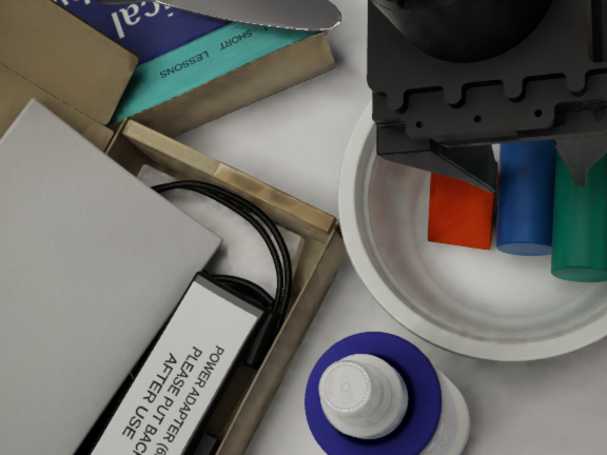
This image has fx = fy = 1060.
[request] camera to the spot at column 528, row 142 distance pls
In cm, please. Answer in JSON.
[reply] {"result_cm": 50.1}
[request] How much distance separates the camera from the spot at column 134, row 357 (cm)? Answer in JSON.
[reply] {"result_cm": 51.5}
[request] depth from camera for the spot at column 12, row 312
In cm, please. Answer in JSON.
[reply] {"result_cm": 49.9}
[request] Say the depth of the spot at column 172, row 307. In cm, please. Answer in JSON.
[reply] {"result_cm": 52.0}
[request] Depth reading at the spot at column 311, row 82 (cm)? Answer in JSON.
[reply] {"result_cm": 56.9}
